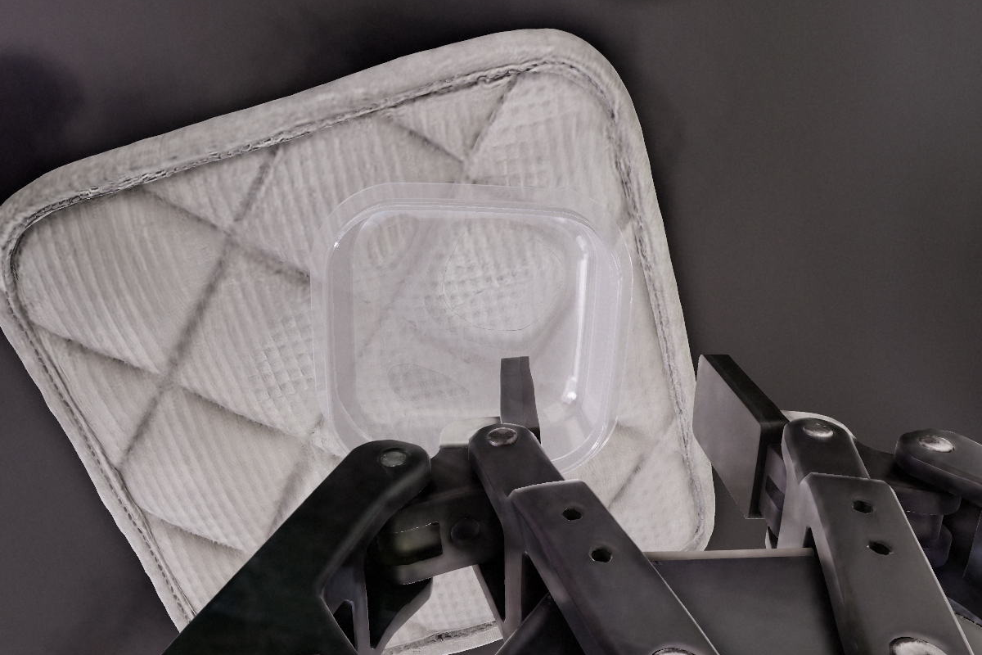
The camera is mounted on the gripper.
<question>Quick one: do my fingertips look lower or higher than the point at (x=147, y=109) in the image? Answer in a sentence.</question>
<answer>The fingertips are lower in the image.</answer>
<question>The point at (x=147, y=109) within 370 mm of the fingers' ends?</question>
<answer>Yes</answer>
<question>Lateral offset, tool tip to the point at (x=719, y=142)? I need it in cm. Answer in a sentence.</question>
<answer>The side offset from the fingertips to the point at (x=719, y=142) works out to 4.6 cm right.</answer>
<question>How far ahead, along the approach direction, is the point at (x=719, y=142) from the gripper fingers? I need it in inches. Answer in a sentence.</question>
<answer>In the pointing direction, the distance still to close between the jaws and the point at (x=719, y=142) is 2.8 in.</answer>
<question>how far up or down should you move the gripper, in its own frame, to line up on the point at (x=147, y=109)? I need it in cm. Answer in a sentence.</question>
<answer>The up/down offset of the point at (x=147, y=109) from the tool axis, in the gripper frame, is 6.3 cm up.</answer>
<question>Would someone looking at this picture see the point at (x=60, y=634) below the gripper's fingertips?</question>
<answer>Yes.</answer>
